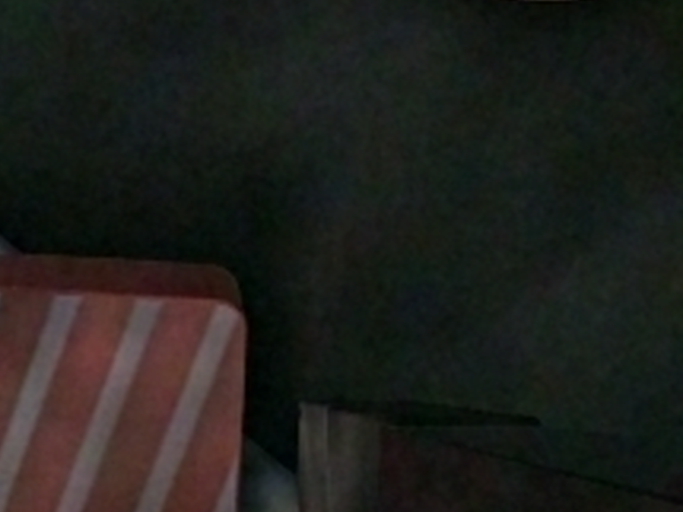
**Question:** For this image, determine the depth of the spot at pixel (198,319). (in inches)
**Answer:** ~3.6 in

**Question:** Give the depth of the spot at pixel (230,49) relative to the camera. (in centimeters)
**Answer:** ~10.5 cm

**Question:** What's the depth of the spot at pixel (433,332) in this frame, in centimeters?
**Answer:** ~11.7 cm

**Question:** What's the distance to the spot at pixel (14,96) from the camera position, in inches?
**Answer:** ~4.0 in

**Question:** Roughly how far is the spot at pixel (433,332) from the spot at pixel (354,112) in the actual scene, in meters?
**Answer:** ~0.025 m

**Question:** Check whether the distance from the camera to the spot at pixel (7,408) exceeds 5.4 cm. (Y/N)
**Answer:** Y

